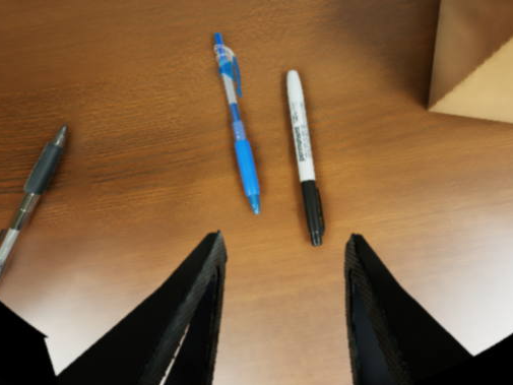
From the fingertips, the nearer of the pen located at 5,244 and the blue pen located at 251,189 is the blue pen.
Looking down the gripper's axis, the fingertips are behind the point at 295,129 by 5 inches.
